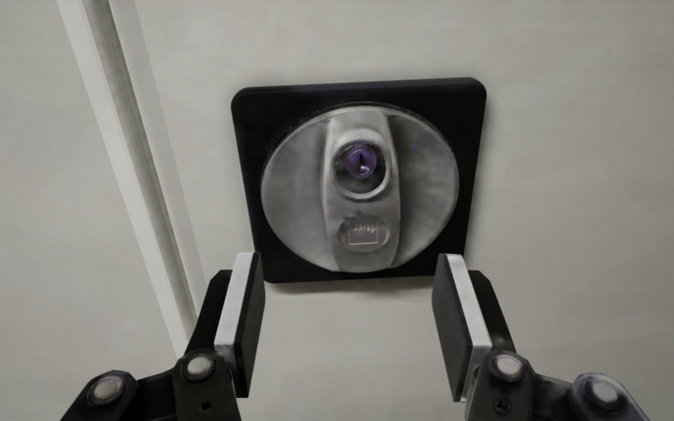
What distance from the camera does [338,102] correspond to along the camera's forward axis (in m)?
0.164

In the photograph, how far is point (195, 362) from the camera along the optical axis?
4.20 inches

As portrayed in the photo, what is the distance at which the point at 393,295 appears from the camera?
22.1 centimetres

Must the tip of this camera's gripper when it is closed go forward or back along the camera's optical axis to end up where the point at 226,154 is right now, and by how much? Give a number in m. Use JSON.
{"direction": "forward", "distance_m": 0.024}

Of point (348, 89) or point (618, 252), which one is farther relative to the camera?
point (618, 252)

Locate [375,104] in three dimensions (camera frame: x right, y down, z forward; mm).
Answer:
(13, -37, 168)

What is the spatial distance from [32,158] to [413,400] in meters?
0.216

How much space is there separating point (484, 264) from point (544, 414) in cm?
11.3

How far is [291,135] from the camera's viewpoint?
0.555 ft

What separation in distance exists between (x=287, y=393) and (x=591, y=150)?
18.7 centimetres

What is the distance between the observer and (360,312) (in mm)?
227

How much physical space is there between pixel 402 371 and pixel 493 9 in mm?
178

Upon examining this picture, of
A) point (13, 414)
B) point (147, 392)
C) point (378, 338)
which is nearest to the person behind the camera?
point (147, 392)

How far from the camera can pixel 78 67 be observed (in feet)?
0.522

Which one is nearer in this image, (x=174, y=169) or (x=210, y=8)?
(x=210, y=8)

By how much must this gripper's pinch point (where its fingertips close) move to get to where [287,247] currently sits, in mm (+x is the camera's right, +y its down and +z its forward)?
(-24, -3, 44)

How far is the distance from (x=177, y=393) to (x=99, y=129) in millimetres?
109

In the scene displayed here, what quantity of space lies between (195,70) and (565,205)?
5.92 inches

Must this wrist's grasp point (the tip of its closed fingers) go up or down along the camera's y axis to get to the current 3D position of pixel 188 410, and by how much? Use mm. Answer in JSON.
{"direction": "down", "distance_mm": 23}

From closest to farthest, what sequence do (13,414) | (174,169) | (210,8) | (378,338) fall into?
(210,8) → (174,169) → (378,338) → (13,414)

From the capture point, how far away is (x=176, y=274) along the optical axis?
0.726 feet

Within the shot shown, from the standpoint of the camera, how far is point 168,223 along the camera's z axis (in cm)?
21.5

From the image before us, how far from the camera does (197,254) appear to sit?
0.204m

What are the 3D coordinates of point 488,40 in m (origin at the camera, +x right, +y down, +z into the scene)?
(0.049, -0.055, 0.158)

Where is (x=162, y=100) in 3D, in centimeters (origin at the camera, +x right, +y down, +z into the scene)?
(-5.9, -3.7, 16.6)

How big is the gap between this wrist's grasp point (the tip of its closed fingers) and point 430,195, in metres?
0.054

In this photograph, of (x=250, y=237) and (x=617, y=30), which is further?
(x=250, y=237)
